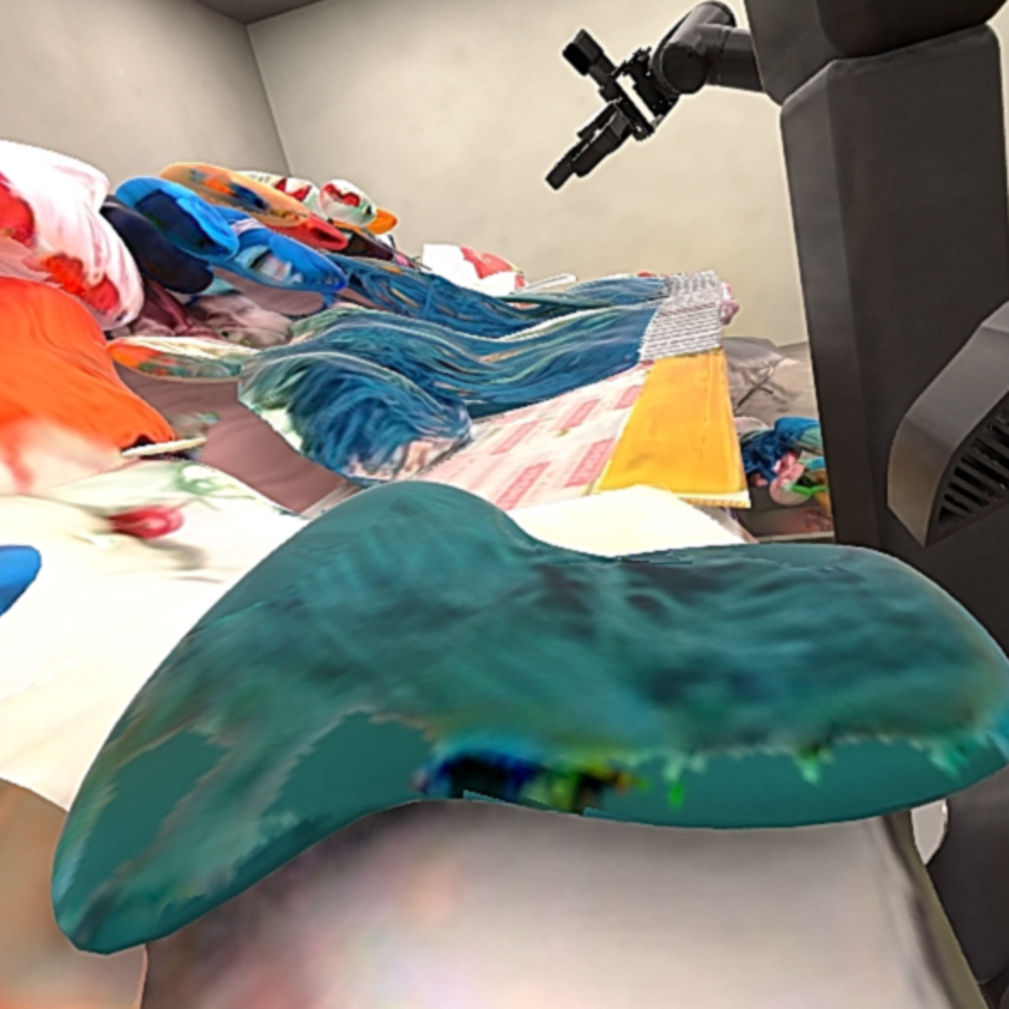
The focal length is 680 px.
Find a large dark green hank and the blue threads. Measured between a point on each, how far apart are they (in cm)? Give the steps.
Large dark green hank: at (424, 645), depth: about 14.0 cm
Blue threads: at (380, 428), depth: about 43.1 cm
Difference across the image: about 11.5 cm
Depth difference = 43.1 - 14.0 = 29.1 cm
Distance = sqrt(difference across the image^2 + depth difference^2) = sqrt(11.5^2 + 29.1^2) = 31.3 cm
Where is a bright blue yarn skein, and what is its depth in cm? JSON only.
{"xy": [168, 206], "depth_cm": 57.7}
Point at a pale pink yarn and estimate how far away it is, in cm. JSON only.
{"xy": [40, 194], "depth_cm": 42.4}
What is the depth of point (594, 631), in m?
0.137
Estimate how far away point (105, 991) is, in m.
0.085
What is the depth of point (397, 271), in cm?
76.1
